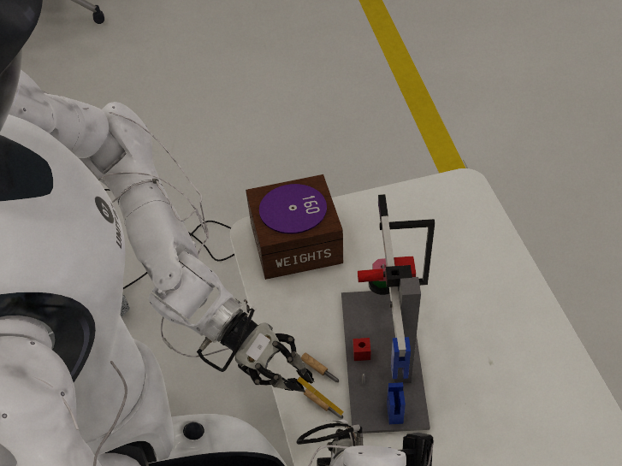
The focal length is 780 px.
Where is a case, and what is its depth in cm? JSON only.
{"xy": [288, 255], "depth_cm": 160.3}
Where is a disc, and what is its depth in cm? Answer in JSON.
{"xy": [275, 203], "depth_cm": 162.8}
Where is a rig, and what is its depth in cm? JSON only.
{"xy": [395, 362], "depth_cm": 125.5}
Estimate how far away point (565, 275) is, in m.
2.46
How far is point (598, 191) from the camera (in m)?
2.65
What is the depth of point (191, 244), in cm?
128.4
